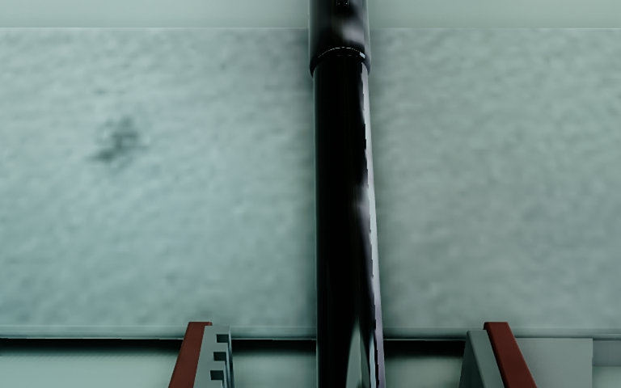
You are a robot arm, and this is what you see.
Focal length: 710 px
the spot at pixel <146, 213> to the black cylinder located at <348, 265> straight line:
4 centimetres
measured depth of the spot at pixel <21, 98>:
15 centimetres
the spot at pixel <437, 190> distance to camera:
14 centimetres
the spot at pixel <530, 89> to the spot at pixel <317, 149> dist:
5 centimetres
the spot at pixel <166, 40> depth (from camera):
16 centimetres
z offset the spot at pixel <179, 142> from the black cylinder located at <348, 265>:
3 centimetres
